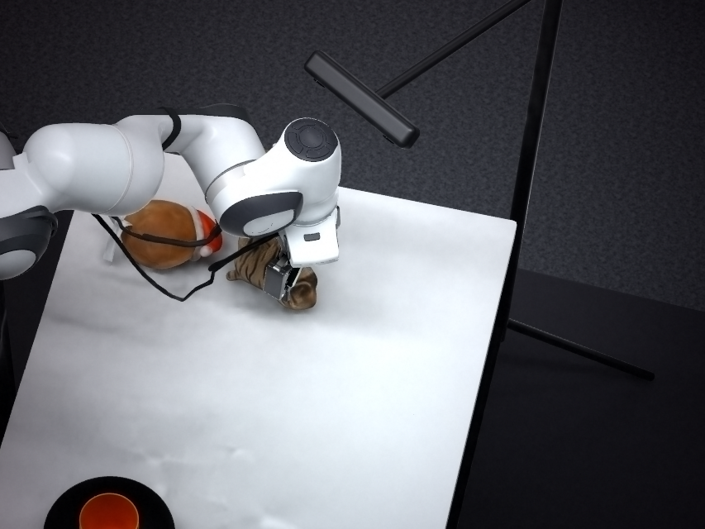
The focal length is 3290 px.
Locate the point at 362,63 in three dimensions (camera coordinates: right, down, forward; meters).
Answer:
(0.017, -0.345, 5.651)

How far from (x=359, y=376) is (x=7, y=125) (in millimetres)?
1282

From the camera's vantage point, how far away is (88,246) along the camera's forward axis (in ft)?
14.991

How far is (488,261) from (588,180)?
99.4 centimetres

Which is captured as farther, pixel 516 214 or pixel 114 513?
pixel 516 214

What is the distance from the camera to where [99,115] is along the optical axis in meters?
5.572

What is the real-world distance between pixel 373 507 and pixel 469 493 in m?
0.865

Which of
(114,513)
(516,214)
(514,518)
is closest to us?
(114,513)

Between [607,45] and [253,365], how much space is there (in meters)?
1.435

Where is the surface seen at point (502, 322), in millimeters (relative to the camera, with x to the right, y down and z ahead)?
(230, 89, 5036)

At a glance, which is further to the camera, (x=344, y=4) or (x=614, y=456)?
(x=344, y=4)

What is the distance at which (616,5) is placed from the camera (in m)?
5.737

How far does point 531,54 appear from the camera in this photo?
223.47 inches

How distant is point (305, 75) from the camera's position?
221.73 inches

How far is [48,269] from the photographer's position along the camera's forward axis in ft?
17.749

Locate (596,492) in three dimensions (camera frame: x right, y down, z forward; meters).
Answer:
(0.388, 0.362, 5.244)

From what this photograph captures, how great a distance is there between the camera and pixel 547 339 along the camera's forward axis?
5132mm

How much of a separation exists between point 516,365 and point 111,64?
2.915 feet

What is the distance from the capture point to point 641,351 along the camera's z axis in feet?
17.651

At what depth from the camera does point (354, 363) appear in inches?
176.90

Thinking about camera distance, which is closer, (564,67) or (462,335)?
(462,335)

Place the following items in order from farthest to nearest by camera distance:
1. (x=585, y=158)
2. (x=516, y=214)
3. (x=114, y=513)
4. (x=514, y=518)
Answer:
(x=585, y=158) → (x=514, y=518) → (x=516, y=214) → (x=114, y=513)

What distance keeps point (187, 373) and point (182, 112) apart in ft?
1.446
